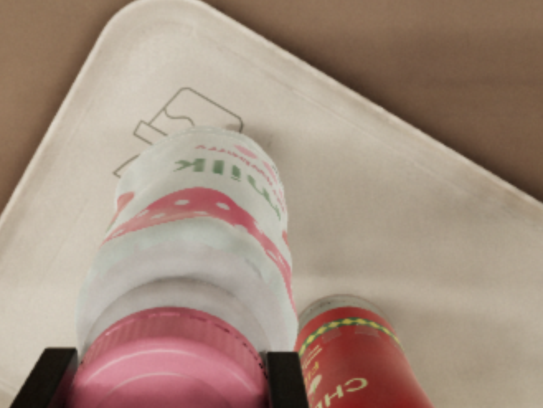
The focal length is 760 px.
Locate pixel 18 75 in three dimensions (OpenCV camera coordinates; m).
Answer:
(-0.117, -0.060, 0.344)

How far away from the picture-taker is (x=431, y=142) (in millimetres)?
346

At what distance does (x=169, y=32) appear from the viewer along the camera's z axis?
33.9 centimetres

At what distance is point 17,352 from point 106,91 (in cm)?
13.5

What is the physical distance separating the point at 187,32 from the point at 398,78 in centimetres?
9.9

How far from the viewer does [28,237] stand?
357 mm

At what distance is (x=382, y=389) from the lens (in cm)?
27.1

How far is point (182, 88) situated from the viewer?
34.5 cm

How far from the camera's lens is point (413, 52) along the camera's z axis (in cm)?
35.0

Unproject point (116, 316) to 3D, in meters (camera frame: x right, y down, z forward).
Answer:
(-0.032, 0.023, 0.156)

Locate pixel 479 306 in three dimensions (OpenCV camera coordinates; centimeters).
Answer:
(9.8, 4.8, 37.6)

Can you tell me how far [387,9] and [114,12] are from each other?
12.4 centimetres

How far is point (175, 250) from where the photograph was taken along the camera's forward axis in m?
0.176

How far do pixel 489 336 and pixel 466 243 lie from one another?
0.156 feet

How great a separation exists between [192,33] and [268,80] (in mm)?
40

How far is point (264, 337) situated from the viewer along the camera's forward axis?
16.5 cm

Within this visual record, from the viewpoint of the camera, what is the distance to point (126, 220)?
0.705ft
